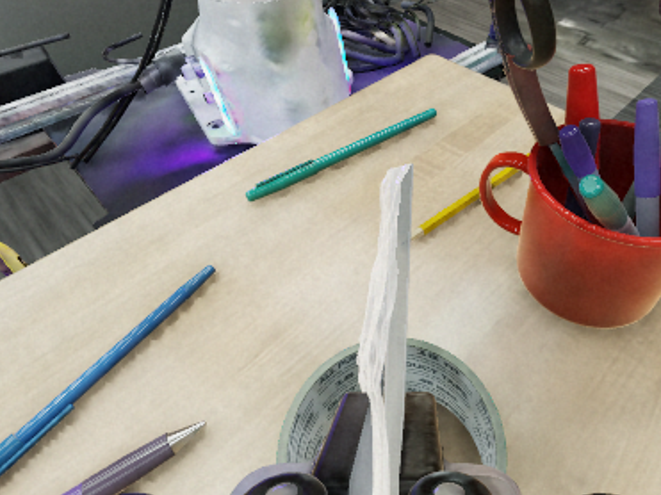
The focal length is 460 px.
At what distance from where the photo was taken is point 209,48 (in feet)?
1.479

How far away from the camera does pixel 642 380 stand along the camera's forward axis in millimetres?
209

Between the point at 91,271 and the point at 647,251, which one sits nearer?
the point at 647,251

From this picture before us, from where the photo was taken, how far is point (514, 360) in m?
0.229

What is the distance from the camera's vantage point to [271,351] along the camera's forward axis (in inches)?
10.17

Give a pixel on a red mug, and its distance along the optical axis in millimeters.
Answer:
(567,269), 204 millimeters

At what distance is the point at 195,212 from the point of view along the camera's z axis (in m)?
0.337

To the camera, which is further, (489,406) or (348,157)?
(348,157)

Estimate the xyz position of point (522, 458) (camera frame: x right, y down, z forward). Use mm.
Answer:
(88, 94, 200)

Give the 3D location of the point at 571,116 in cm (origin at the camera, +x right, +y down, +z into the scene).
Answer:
(11.9, -6.5, 20.4)

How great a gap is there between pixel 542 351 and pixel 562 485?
2.44 inches

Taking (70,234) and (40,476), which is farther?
(70,234)

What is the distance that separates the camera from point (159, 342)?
0.900ft

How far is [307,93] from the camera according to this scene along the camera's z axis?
463 millimetres

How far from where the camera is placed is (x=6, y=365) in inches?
11.10

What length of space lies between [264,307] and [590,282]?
175 mm

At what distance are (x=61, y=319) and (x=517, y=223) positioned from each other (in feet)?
0.865

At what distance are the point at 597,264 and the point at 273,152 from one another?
0.256 metres
